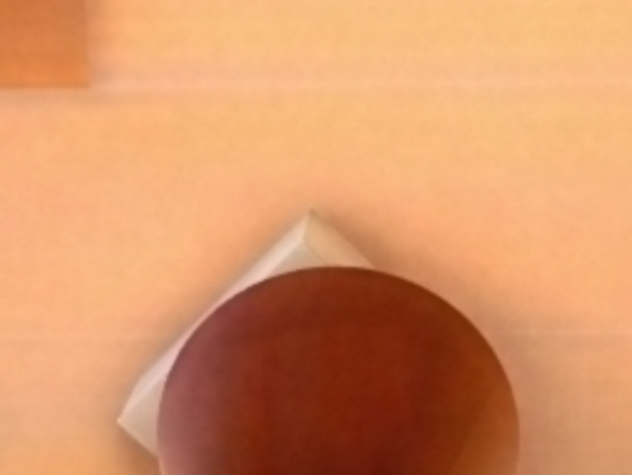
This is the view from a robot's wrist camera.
The spot at pixel (60,106) appears at a camera distance of 7.2 inches.
In camera coordinates, the dark red pawn near (363,390) has a depth of 5.9 inches.
The depth of the spot at pixel (540,6) is 6.9 inches.
